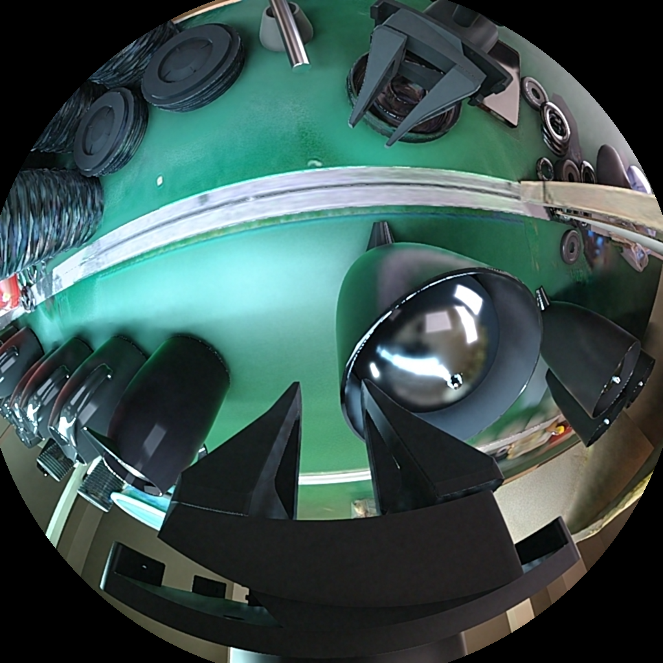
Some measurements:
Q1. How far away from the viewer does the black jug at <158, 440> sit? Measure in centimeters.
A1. I'd say 17.6 cm.

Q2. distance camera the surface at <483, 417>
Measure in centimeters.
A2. Its depth is about 14.5 cm.

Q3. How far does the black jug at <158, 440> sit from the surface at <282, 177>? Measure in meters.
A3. Best guess: 0.294 m.

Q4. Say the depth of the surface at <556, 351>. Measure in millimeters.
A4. The surface at <556, 351> sits about 239 mm away.

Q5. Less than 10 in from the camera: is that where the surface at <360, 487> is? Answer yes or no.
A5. No

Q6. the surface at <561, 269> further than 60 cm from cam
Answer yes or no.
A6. No

